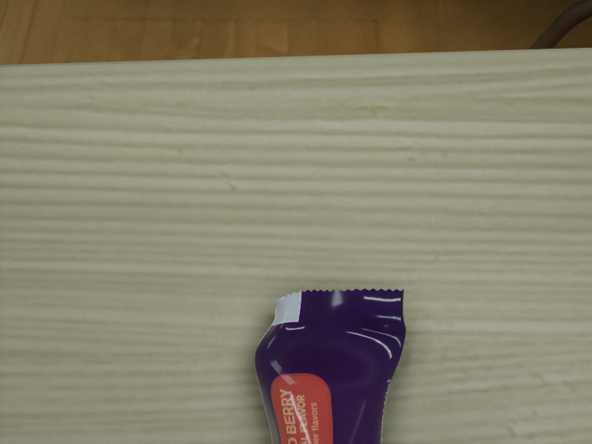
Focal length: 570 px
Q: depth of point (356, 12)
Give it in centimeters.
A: 114 cm
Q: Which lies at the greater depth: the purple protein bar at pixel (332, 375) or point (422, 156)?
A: Point (422, 156)
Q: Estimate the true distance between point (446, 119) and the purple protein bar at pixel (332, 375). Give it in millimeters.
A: 114 mm
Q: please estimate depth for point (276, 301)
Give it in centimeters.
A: 18 cm
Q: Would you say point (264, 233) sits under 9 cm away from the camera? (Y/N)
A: N
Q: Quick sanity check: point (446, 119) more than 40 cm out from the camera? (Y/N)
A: N
